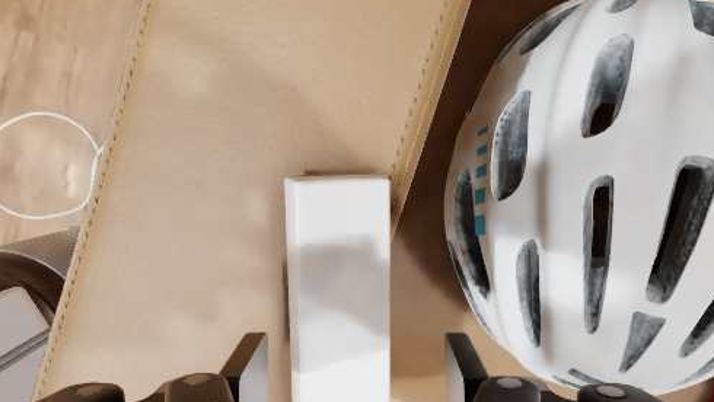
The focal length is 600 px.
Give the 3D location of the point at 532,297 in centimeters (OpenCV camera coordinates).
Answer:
(9.7, 5.3, 32.6)

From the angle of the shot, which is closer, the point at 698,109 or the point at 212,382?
the point at 212,382

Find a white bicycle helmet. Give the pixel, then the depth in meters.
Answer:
(691, 51), 0.295 meters

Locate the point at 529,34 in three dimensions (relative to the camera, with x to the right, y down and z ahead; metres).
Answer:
(0.101, -0.097, 0.347)

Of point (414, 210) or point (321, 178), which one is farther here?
point (414, 210)

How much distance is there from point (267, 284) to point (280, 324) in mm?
13

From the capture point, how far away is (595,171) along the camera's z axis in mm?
290

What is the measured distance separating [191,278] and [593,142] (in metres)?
0.203

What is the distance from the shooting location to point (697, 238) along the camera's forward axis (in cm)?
28.6

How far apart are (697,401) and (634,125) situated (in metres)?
0.241

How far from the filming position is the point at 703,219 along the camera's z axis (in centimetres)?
28.6

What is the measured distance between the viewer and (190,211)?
0.626 feet

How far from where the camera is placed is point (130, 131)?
7.52 inches

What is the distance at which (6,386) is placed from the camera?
48.4 cm

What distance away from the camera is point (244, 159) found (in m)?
0.188

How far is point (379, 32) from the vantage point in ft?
0.599

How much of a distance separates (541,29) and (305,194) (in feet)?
0.785

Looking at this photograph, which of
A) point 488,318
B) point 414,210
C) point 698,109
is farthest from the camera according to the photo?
point 414,210
